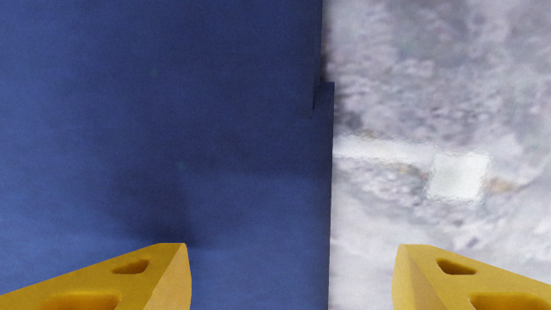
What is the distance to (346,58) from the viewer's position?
0.089 m

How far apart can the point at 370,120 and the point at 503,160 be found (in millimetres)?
28

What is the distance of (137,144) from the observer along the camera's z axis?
0.094m

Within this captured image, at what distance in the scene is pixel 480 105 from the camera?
9.3 cm

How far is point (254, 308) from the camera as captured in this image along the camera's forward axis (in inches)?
4.64

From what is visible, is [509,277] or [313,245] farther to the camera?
[313,245]

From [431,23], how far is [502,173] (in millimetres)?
36

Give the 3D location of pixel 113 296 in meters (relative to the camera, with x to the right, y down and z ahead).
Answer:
(-0.024, 0.021, 0.076)

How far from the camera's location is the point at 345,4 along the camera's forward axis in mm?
84

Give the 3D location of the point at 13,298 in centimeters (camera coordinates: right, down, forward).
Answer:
(-3.8, 2.1, 7.5)

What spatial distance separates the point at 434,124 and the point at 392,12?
0.077ft

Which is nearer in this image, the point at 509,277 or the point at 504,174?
the point at 509,277

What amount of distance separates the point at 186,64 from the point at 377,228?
5.4cm

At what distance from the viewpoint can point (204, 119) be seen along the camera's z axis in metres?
0.091

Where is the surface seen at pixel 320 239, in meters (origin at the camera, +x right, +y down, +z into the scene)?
(0.009, 0.018, 0.106)

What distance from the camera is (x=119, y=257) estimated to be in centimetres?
8.8

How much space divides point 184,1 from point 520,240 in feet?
0.281

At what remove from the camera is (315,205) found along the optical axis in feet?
0.330

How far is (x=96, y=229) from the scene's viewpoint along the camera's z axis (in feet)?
0.347

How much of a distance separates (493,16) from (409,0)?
0.014 metres
